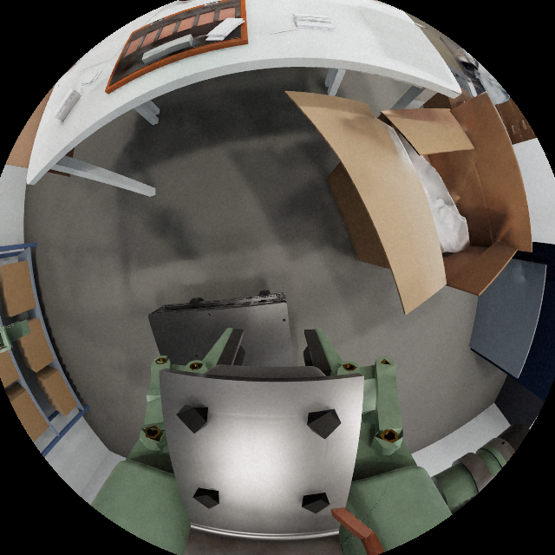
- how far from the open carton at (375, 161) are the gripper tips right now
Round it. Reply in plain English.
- The distance from the fingertips to the open carton at (375, 161) is 0.39 m.
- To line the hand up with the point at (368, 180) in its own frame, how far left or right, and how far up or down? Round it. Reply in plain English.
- The in-plane displacement from the gripper axis to the point at (368, 180) amounts to 0.18 m to the right and 0.19 m up.
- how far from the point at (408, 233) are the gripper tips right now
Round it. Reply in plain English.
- The distance from the fingertips to the point at (408, 233) is 0.37 m.
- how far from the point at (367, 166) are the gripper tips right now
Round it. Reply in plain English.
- The distance from the fingertips to the point at (367, 166) is 0.37 m.
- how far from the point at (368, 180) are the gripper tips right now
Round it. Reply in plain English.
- The distance from the fingertips to the point at (368, 180) is 0.35 m.
